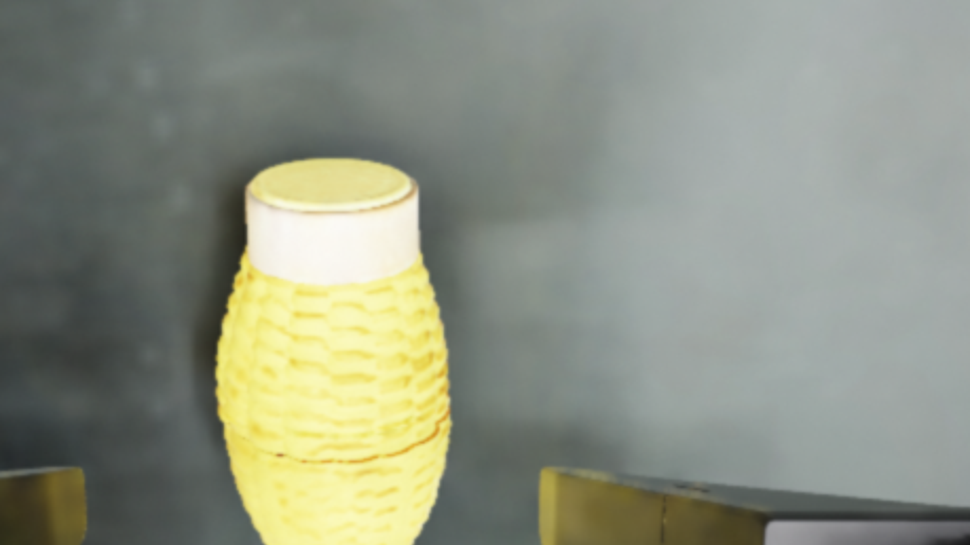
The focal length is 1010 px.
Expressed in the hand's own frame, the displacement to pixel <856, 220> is 92 mm to the right, 37 mm up and 29 mm forward.
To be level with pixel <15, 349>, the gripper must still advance 44 mm.
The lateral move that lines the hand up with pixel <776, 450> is 85 mm to the right.
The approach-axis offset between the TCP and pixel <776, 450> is 37 mm.
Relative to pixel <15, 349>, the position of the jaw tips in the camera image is lower.
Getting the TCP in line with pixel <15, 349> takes 61 mm to the left and 9 mm up.
